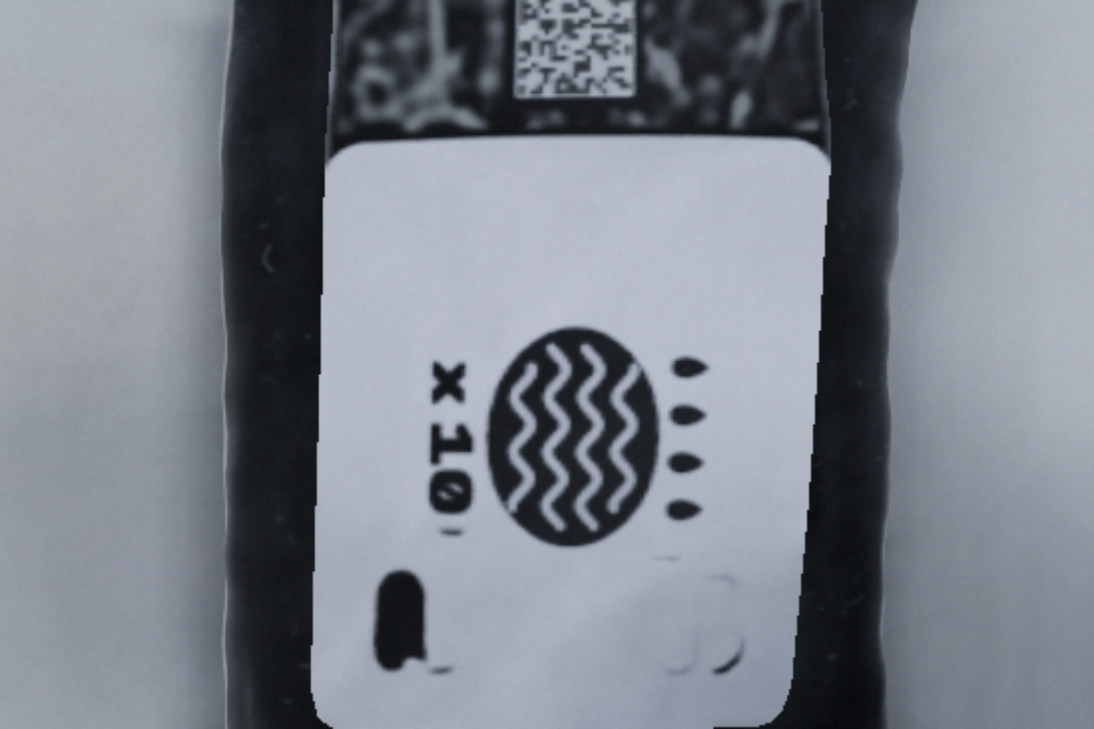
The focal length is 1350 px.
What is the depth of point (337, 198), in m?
0.149
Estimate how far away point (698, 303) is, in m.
0.145
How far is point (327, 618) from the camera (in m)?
0.147
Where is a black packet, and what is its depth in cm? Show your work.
Position in the image: (676, 600)
Opposite edges: (221, 393), (890, 398)
Size in pixels = √((890 − 221)² + (398 − 393)²) = 669 px
Real size ≈ 7.7 cm
Distance from the camera = focal length × real size / size in pixels = 1350 × 7.7 / 669 = 15.5 cm
